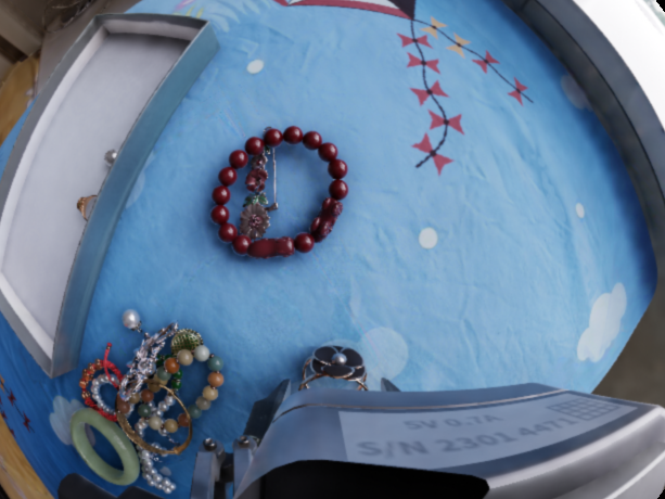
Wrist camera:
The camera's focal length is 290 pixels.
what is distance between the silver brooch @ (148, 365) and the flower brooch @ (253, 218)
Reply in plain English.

Around 11cm.

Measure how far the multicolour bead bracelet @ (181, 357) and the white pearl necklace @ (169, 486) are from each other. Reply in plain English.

roughly 14cm

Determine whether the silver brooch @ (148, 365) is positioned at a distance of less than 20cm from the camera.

yep

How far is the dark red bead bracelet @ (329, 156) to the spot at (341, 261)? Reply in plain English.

My estimate is 6cm.

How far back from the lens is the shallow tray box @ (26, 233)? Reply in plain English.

Around 16cm.

